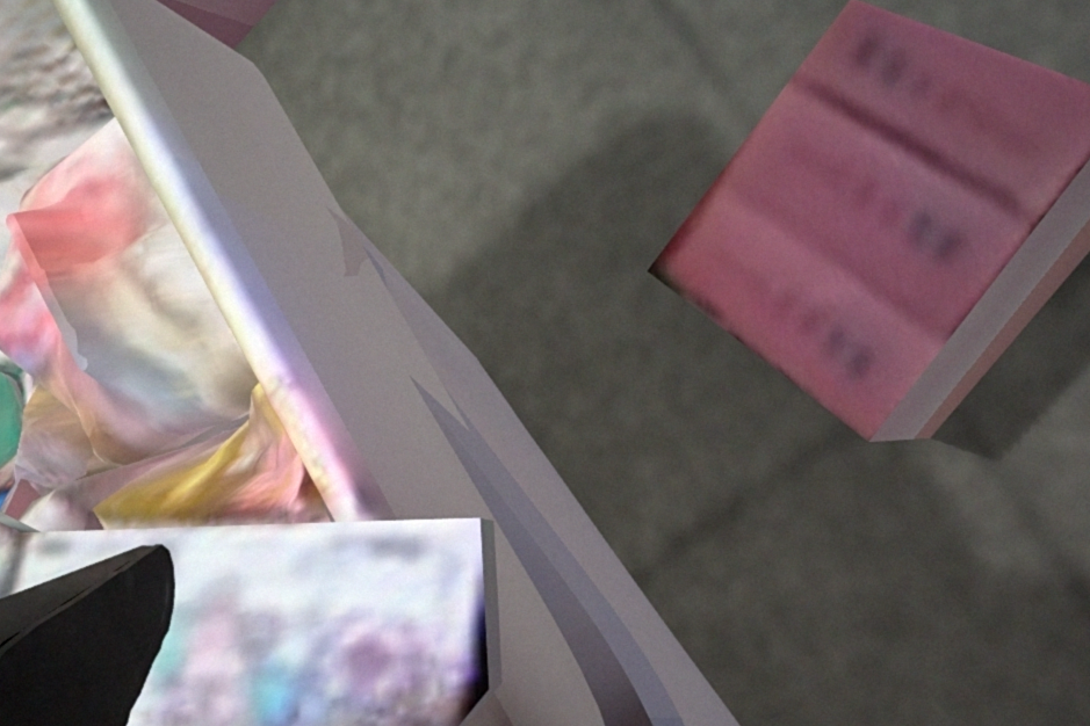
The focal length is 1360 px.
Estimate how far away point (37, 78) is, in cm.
30.1
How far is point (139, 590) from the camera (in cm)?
11.5
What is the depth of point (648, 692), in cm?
26.1
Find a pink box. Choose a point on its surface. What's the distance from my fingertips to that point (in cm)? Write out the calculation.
Where the fingertips would meet: at (656, 554), depth: about 12.9 cm
Pink box: at (870, 244), depth: about 29.9 cm
Ahead = object depth - fingertip depth = 29.9 - 12.9 = 17.0 cm
Right of the fingertips: about 6.4 cm
Down from the fingertips: about -4.9 cm
Total distance = sqrt(ahead^2 + right^2 + down^2) = sqrt(17.0^2 + 6.4^2 + (-4.9)^2) = 18.8 cm
